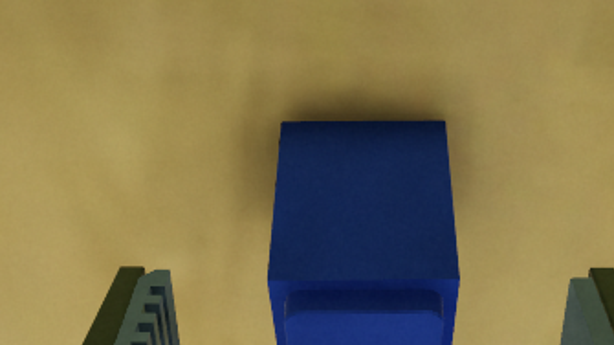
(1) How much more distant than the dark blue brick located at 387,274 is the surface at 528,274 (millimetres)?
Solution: Estimated 59 mm.
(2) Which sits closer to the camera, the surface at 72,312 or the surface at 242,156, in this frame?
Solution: The surface at 242,156 is closest.
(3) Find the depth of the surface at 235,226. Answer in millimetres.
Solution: The surface at 235,226 sits about 196 mm away.
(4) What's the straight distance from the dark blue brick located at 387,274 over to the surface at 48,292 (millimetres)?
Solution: ~105 mm
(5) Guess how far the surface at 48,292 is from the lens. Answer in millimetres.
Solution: Maybe 217 mm.
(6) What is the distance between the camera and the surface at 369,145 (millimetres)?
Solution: The surface at 369,145 sits about 166 mm away.
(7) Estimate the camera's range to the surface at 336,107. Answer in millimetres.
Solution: Somewhere near 169 mm.
